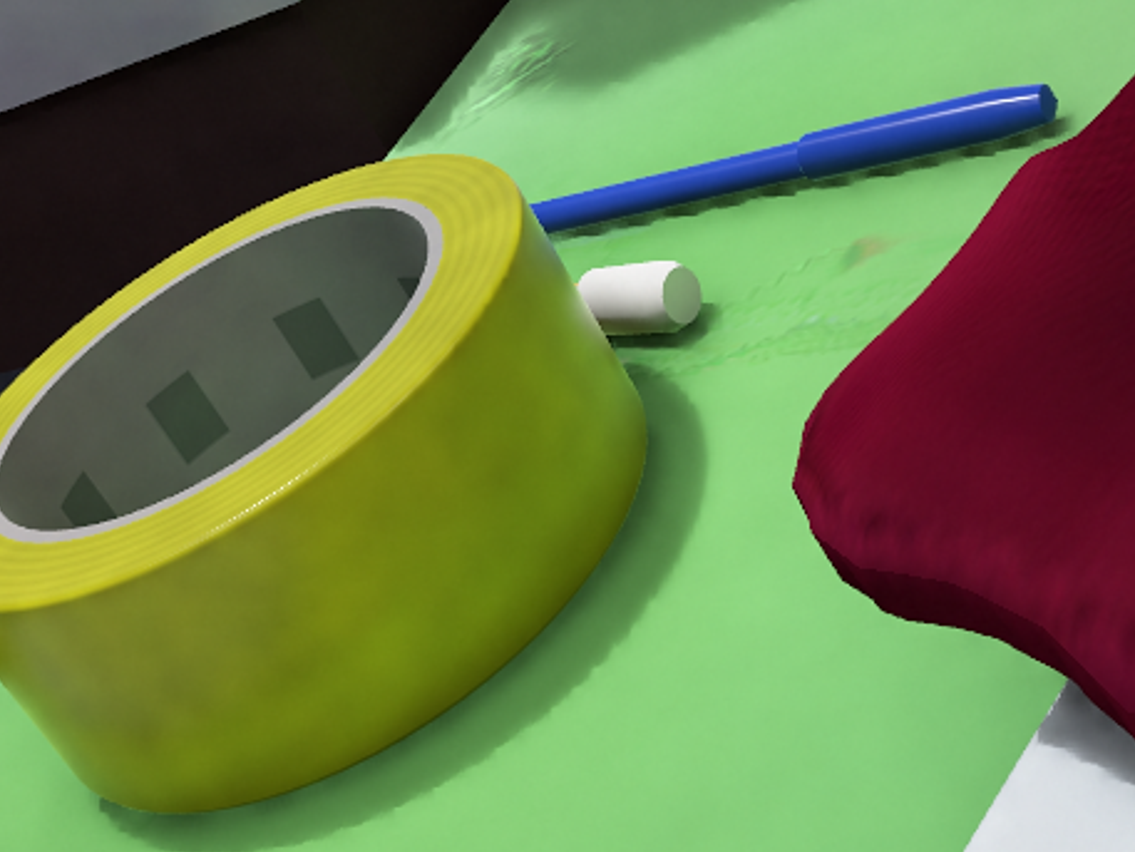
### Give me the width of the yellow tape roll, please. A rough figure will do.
4 inches.

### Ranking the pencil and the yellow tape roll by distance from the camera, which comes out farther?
The pencil.

